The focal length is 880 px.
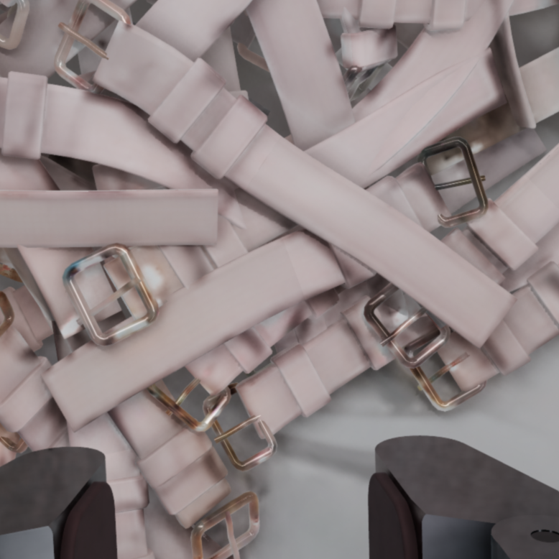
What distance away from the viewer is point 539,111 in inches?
12.08

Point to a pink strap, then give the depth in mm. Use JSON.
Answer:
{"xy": [376, 243], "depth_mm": 277}

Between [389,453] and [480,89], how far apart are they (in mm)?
144

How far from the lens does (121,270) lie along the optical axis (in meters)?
0.264

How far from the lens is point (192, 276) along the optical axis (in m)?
0.269

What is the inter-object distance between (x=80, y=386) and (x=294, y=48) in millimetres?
123

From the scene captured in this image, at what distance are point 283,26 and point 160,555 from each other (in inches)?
7.05

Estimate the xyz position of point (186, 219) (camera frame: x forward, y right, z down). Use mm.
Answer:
(262, -28, -18)

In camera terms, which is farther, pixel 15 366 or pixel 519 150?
pixel 519 150

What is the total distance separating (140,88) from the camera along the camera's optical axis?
0.254 meters

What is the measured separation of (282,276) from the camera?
0.275 meters

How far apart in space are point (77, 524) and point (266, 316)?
11.9 centimetres

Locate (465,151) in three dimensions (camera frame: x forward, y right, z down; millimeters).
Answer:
(283, 59, -41)

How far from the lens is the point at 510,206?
0.939 feet

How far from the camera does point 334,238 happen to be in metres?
0.274

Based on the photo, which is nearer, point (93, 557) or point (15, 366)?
point (93, 557)

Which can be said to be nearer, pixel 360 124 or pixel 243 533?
pixel 360 124

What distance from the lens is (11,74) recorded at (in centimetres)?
24.6
